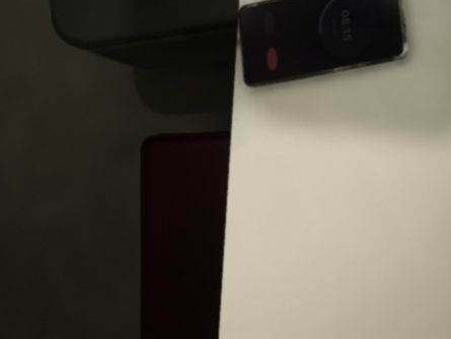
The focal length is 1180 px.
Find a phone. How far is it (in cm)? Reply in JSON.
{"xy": [314, 46], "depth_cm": 114.4}
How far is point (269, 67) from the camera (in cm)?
116.1
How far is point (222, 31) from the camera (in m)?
1.73
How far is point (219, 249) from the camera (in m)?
1.52
